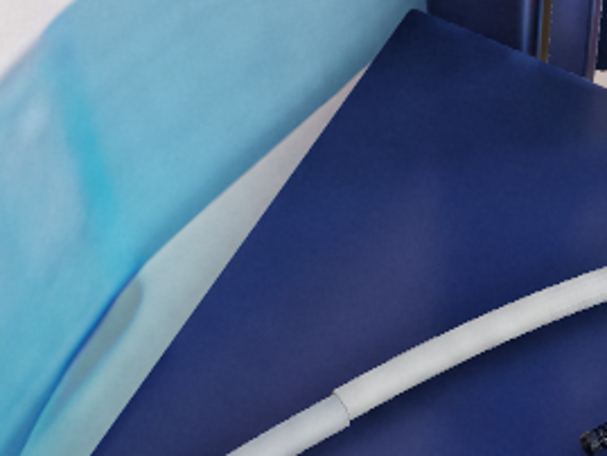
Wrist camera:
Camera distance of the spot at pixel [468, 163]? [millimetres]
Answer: ~295 mm
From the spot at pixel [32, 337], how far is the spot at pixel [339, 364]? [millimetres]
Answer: ~58 mm
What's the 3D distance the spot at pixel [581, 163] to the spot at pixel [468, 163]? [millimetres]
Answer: ~24 mm
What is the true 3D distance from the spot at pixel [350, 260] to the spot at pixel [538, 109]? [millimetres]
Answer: ~58 mm
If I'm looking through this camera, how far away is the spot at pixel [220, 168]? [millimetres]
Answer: ~305 mm
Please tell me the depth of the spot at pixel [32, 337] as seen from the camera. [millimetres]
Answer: ~270 mm
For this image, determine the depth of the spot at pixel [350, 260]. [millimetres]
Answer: ~281 mm
